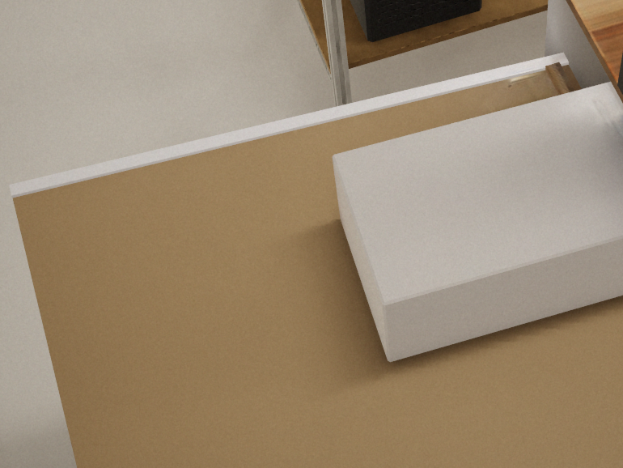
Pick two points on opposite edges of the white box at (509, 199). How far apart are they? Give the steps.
Actual span ≈ 18.8 cm
Endpoints: (485, 115), (543, 318)
Span in pixels = √((543 - 485)² + (318 - 115)²) = 211 px
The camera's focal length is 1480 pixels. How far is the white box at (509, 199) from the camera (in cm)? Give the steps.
Distance from the camera = focal length × actual span / span in pixels = 1480 × 18.8 / 211 = 131.9 cm
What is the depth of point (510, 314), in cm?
130.2
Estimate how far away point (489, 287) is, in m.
1.251
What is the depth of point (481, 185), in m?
1.288
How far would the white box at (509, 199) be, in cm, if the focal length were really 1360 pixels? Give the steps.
Distance from the camera = focal length × actual span / span in pixels = 1360 × 18.8 / 211 = 121.2 cm
